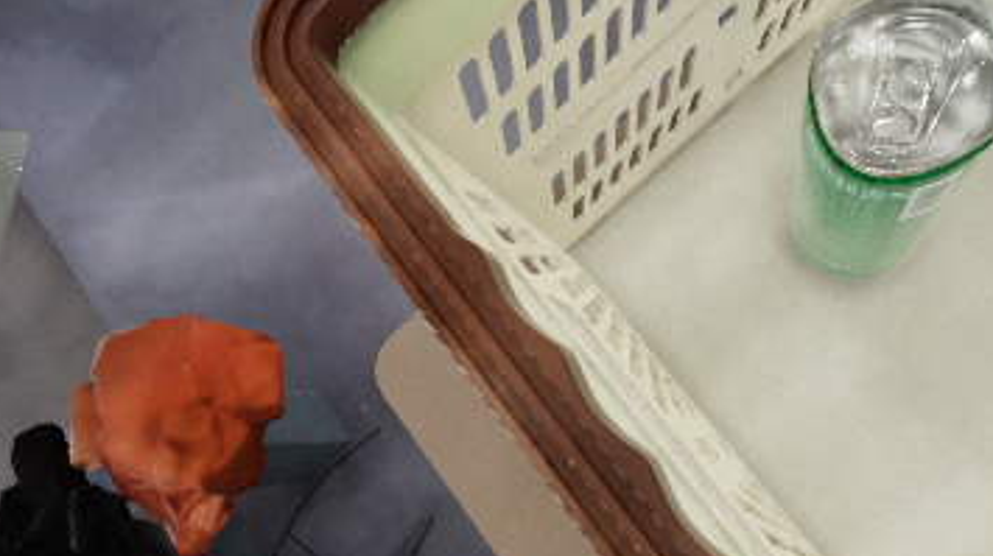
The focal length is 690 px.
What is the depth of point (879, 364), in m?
0.298
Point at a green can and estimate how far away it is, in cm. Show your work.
Pixel: (868, 180)
Opposite edges: (811, 65), (964, 181)
Apparent span = sqrt((964 - 811)^2 + (181 - 65)^2) = 192 px
Physical span ≈ 5.4 cm
Distance from the camera = focal length * physical span / apparent span = 690 * 5.4 / 192 = 19.4 cm
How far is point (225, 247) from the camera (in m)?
1.518
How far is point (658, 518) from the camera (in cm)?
11.5
